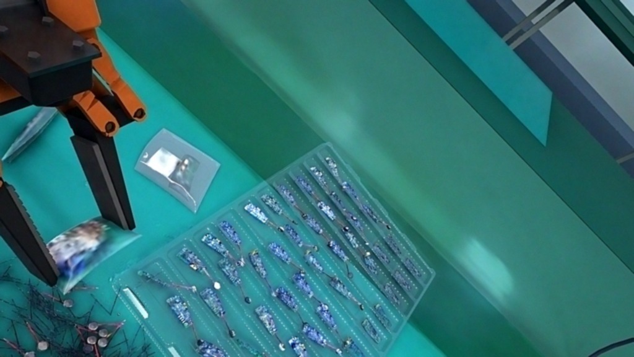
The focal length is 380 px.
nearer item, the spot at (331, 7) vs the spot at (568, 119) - the spot at (331, 7)
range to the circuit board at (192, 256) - 35cm
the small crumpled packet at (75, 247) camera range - 21cm
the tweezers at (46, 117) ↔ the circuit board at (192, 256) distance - 18cm
